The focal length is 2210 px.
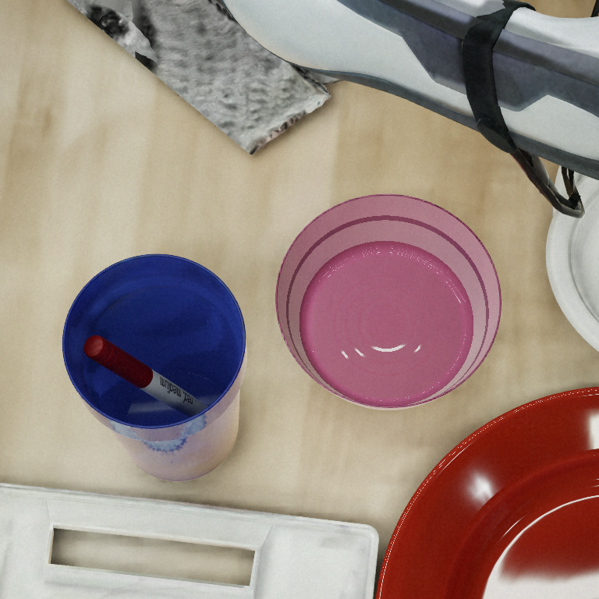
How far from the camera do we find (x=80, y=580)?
3.796 ft

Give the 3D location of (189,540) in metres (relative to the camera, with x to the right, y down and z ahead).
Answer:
(-0.058, 0.126, 1.158)

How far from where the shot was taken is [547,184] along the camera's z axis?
107.5 cm

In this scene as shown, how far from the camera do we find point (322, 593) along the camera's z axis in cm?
116.0

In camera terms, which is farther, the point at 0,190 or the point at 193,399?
the point at 0,190

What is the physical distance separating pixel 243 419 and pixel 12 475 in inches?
5.04

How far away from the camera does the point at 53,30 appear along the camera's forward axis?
4.186 ft

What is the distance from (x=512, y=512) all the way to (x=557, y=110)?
1.204 ft

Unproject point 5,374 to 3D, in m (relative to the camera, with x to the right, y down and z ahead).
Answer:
(-0.161, 0.041, 1.209)

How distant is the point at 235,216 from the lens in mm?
1236

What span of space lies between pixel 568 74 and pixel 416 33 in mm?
72

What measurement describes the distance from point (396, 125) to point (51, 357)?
0.235m

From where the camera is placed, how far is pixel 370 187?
4.067 ft

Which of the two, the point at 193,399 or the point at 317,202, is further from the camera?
the point at 317,202

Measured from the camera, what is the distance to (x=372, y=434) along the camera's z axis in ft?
3.916

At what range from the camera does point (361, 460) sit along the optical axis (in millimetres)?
1189
